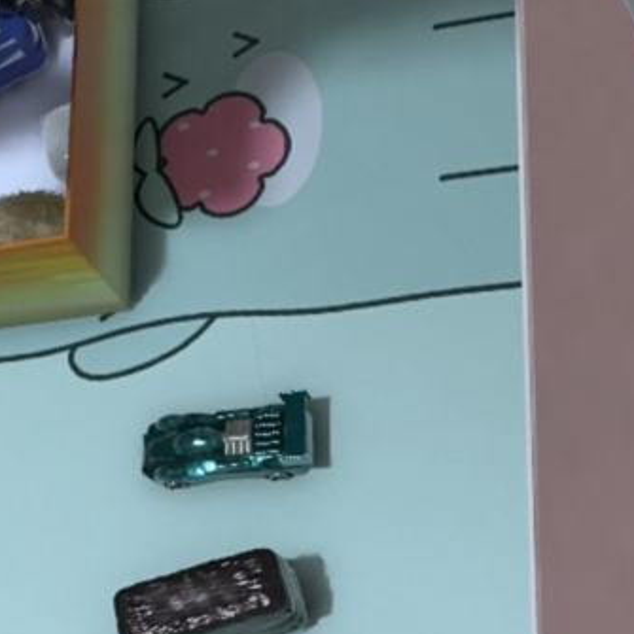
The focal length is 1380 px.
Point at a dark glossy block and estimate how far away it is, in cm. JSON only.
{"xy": [246, 614], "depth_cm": 48.4}
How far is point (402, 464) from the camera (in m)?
0.529
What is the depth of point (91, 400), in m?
0.584
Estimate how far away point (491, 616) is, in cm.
49.6
